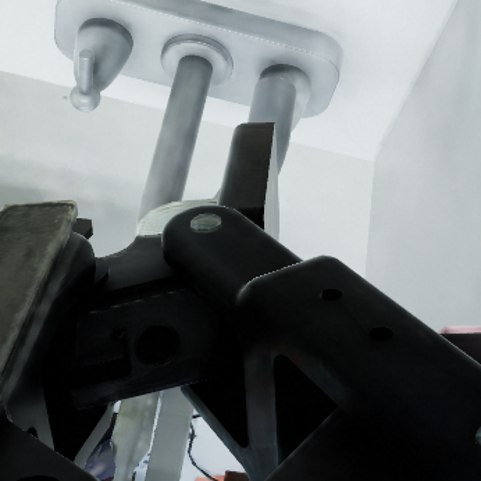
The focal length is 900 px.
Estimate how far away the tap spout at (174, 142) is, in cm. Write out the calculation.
Real size: about 1.9 cm
Edge pixels: (157, 138), (194, 147)
Apparent size = sqrt((194 - 157)^2 + (147 - 138)^2) = 38 px
Depth = focal length * real size / apparent size = 900 * 1.9 / 38 = 45.0 cm
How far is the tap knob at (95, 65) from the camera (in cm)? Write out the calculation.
Real size: about 2.5 cm
Edge pixels: (73, 54), (117, 76)
Apparent size = sqrt((117 - 73)^2 + (76 - 54)^2) = 49 px
Depth = focal length * real size / apparent size = 900 * 2.5 / 49 = 45.9 cm
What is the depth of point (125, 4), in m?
0.47
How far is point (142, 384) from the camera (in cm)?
12.1
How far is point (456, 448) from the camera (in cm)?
7.5
